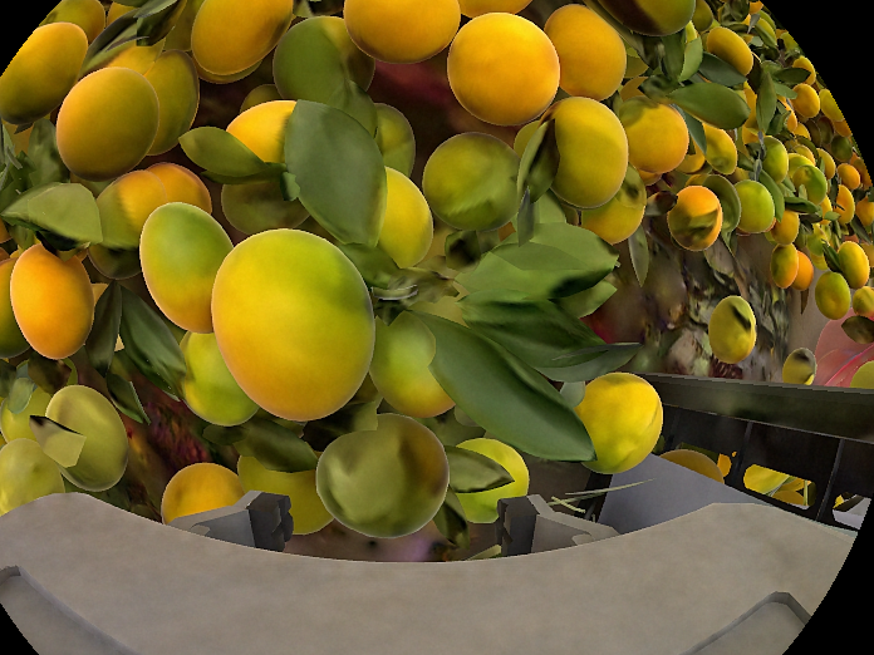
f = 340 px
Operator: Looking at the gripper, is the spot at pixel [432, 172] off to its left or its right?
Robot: right
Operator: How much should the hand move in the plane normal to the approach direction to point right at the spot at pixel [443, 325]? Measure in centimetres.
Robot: right 1.8; up 6.7
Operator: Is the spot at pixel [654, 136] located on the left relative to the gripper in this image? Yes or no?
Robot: no
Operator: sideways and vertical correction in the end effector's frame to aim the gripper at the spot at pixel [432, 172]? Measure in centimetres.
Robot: right 1.7; up 14.6
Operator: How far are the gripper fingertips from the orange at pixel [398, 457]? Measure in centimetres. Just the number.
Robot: 2.2
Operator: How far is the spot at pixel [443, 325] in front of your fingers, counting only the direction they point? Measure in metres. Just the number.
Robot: 0.005
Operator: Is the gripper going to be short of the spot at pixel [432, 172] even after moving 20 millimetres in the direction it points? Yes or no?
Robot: yes
